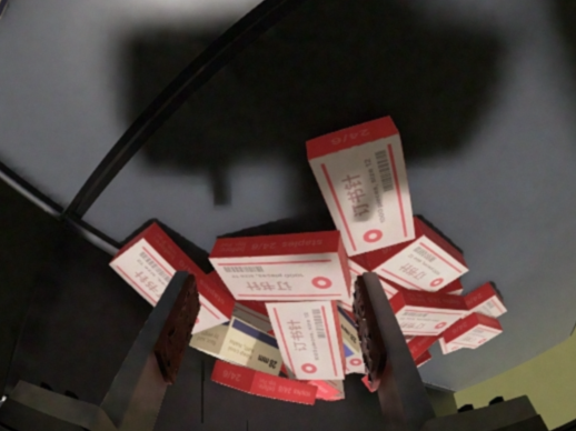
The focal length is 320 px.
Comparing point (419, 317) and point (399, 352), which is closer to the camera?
point (399, 352)

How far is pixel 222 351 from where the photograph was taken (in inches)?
6.73

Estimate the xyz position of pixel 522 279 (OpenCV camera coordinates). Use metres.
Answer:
(0.227, 0.063, 0.252)

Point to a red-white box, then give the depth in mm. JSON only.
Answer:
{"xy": [306, 328], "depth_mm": 180}

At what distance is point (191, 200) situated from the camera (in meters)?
0.155

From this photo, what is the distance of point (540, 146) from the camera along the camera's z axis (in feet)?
0.464

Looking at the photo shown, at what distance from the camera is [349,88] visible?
4.68 inches

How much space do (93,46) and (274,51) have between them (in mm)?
70

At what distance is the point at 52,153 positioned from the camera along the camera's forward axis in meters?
0.127

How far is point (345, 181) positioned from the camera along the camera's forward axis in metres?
0.134

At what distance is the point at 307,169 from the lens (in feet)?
0.481

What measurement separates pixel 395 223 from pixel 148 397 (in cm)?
13.0

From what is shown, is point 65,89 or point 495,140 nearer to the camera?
point 65,89

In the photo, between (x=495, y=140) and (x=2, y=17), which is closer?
(x=2, y=17)

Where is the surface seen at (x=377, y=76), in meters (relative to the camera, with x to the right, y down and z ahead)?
(0.035, -0.055, 0.115)

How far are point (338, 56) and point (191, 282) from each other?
99 mm

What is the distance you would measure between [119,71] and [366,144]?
102mm

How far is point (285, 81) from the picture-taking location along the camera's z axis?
11.6 cm
